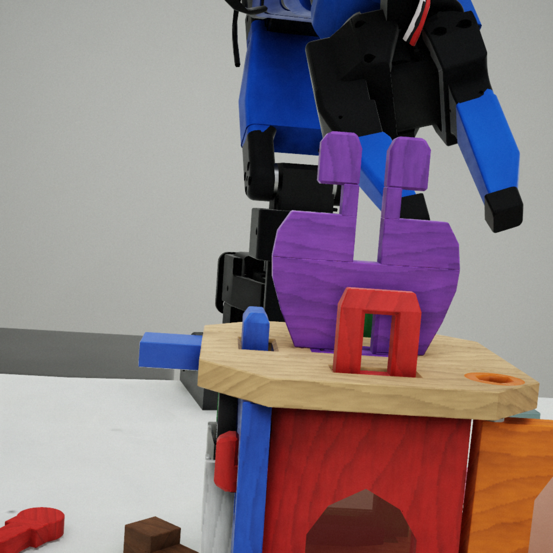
(1) Depth reading at the purple plate @ (432, 271)? Answer in a sentence.
Solution: I'd estimate 0.26 m.
(2) How far is it from the purple plate @ (432, 271) over to pixel (358, 454)? Answer in a sentence.
Solution: My estimate is 0.06 m.
(3) How much distance separates the camera from the wooden octagonal panel @ (490, 382)? Tell me briefly.
Solution: 0.23 m from the camera.
